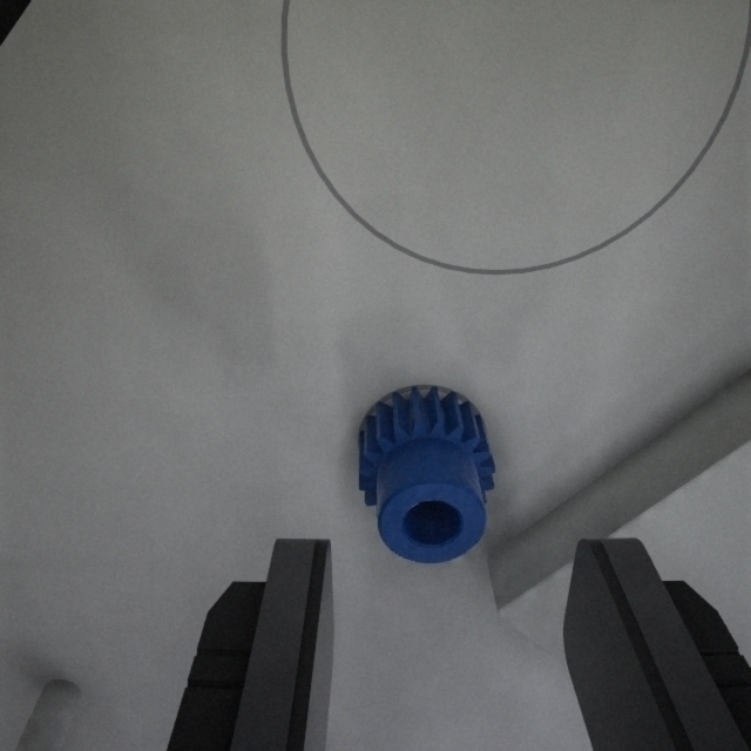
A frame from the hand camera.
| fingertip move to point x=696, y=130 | 3 cm right, 5 cm up, 4 cm forward |
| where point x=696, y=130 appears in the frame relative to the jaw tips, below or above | above |
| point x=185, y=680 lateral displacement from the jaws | 5 cm left |
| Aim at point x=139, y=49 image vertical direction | up |
